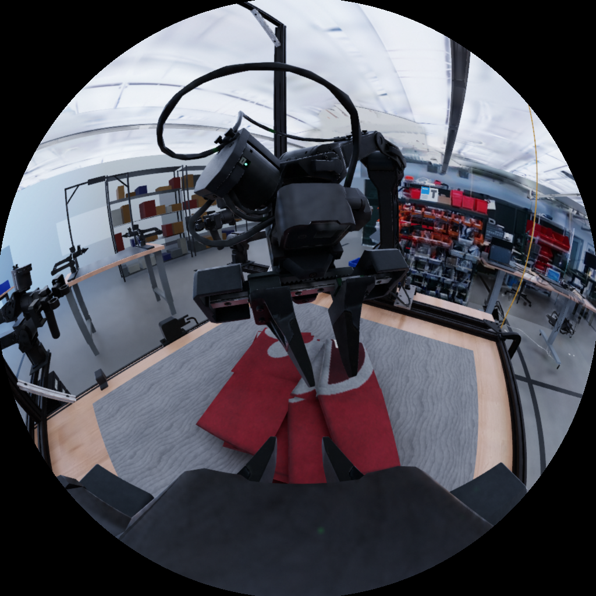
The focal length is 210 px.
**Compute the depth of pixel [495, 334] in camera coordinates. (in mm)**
374 mm

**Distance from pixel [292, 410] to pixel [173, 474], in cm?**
14.7 cm

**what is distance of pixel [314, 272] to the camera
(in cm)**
15.7 cm

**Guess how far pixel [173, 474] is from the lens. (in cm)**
12.7 cm

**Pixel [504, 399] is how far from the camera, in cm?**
22.4 cm

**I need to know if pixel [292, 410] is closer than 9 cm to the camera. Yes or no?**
no

